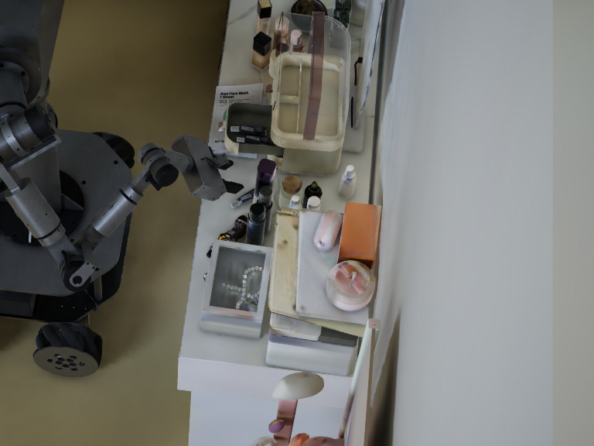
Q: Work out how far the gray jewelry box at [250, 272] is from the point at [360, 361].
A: approximately 74 cm
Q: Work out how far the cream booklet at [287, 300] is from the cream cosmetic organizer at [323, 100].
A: approximately 49 cm
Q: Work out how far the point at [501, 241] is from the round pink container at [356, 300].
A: approximately 161 cm
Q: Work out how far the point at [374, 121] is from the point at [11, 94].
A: approximately 116 cm
